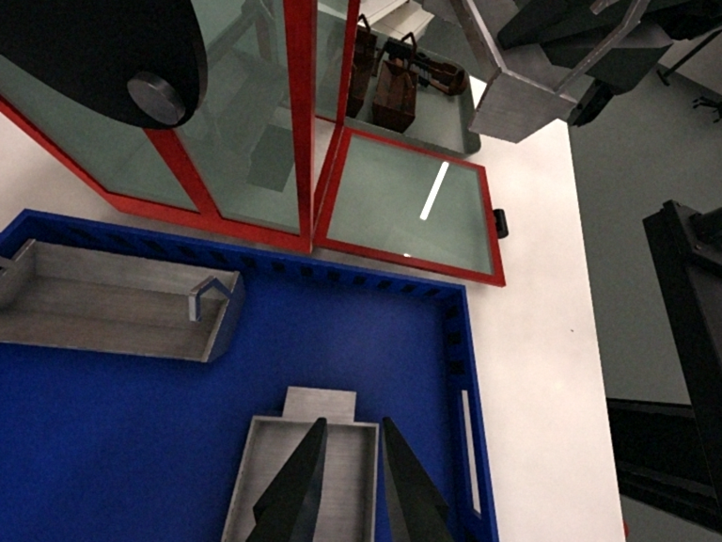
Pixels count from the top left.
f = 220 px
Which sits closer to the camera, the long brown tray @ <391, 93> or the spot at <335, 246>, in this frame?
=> the spot at <335, 246>
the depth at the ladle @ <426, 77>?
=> 332 millimeters
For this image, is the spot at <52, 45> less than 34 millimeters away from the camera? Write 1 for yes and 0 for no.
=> 0
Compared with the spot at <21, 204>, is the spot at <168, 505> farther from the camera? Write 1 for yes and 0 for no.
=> 0
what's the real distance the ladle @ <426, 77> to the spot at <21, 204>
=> 460 millimeters
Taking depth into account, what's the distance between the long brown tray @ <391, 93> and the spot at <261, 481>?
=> 408 millimeters
